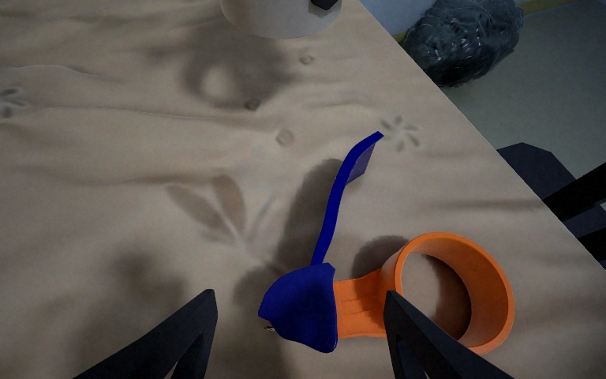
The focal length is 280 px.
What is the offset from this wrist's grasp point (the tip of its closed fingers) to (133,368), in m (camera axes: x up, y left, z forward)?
(0.005, 0.035, -0.047)

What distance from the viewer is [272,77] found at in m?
0.31

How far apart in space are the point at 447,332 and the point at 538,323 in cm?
6.1

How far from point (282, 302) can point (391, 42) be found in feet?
1.10

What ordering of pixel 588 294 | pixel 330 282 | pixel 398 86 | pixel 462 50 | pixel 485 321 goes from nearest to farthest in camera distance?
1. pixel 330 282
2. pixel 485 321
3. pixel 588 294
4. pixel 398 86
5. pixel 462 50

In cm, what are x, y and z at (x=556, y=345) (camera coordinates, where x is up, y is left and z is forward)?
(-10.2, -16.6, 18.2)

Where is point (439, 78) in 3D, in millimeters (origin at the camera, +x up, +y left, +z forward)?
(525, -644, 1315)

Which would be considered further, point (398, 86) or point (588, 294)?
point (398, 86)

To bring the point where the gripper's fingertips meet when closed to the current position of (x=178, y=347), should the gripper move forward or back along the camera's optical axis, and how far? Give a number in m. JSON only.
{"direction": "back", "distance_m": 0.030}

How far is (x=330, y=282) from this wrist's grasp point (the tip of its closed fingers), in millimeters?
47

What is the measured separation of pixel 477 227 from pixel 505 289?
0.07 metres

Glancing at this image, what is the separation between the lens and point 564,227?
0.743 feet

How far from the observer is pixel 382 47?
1.109ft

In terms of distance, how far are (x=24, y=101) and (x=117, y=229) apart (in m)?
0.19

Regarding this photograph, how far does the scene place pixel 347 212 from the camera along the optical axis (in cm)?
23.3

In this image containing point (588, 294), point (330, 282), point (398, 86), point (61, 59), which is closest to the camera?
point (330, 282)

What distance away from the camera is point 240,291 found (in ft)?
0.66

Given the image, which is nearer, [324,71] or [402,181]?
[402,181]

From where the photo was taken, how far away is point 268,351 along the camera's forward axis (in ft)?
0.59

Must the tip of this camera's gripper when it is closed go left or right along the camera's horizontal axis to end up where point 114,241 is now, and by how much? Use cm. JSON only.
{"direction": "left", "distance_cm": 14.4}

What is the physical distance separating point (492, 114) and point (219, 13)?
1364 millimetres

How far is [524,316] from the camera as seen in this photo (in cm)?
19.6

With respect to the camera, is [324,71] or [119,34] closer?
[324,71]

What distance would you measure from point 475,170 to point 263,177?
192 mm

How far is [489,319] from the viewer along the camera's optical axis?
17.1cm

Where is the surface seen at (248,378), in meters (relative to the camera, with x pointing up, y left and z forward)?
(-0.116, 0.034, 0.171)

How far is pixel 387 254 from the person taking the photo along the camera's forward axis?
0.709 ft
